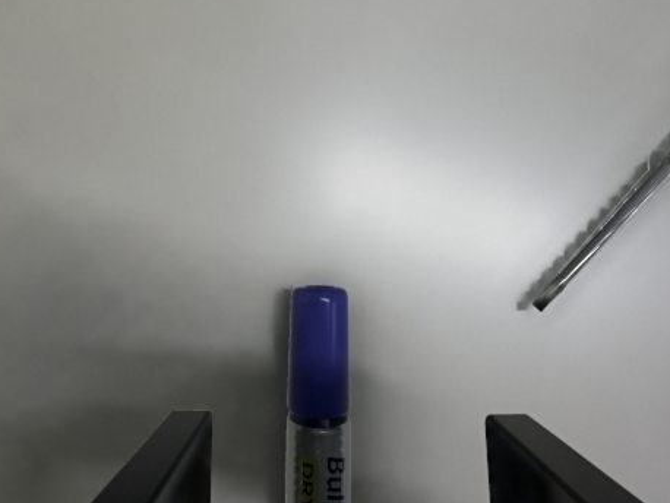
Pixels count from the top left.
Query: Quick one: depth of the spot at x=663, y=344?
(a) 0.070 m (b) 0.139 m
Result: b
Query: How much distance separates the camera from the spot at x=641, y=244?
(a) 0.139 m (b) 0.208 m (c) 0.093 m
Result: a
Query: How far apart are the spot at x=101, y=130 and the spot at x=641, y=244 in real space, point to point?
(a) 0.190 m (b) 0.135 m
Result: a
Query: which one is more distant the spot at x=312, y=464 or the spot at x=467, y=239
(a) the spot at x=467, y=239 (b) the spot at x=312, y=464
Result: a
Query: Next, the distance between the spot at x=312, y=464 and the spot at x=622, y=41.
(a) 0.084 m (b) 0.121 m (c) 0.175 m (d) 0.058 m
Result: c
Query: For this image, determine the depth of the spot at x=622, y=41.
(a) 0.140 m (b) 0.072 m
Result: a
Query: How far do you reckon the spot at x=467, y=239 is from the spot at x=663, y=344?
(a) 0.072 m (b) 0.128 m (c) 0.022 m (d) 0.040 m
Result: a
